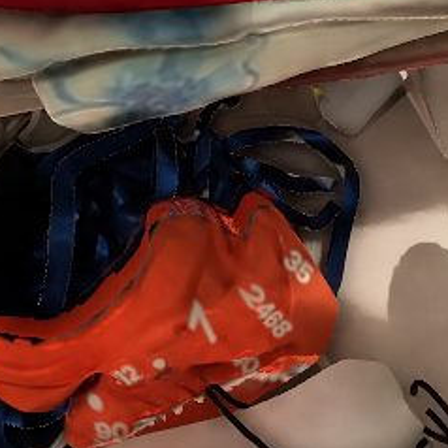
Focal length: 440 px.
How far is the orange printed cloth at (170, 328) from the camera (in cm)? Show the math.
True span: about 13.4 cm
Edges: (57, 408), (299, 239)
Apparent span = sqrt((299 - 57)^2 + (408 - 239)^2) = 295 px
Distance from the camera = focal length * true span / apparent span = 440 * 13.4 / 295 = 20.0 cm
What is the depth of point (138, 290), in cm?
19.8
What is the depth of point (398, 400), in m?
0.18
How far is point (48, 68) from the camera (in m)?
0.10
